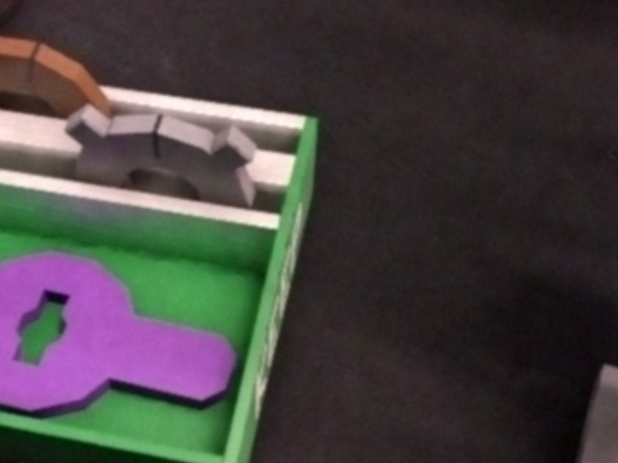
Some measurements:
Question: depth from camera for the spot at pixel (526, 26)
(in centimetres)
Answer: 47.1

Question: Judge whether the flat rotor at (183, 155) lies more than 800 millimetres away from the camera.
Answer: no

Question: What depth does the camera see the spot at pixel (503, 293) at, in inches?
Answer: 15.1

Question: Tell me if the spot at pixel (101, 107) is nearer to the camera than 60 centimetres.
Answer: yes

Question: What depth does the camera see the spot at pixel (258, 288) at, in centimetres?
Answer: 36.0

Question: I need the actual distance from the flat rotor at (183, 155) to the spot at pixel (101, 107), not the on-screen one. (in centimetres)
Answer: 4.8

